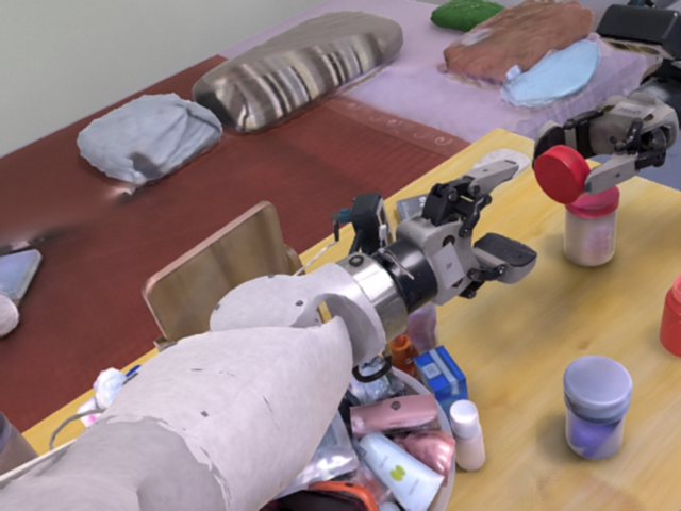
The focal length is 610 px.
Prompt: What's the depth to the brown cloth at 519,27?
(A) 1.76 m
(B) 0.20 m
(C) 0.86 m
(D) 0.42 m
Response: (A) 1.76 m

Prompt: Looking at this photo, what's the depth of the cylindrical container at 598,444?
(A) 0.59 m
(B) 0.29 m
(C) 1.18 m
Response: (A) 0.59 m

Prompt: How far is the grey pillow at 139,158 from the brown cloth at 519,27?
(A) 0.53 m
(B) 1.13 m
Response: (B) 1.13 m

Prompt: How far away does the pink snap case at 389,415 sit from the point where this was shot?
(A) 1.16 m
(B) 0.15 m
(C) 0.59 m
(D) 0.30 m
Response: (C) 0.59 m

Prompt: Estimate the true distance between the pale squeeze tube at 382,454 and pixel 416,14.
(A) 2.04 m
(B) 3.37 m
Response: (A) 2.04 m

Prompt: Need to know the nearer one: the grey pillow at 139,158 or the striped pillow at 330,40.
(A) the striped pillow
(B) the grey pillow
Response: (B) the grey pillow

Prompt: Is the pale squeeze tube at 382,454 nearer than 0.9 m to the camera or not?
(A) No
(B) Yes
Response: (B) Yes

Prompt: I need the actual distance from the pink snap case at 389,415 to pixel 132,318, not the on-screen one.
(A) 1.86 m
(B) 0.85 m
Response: (B) 0.85 m

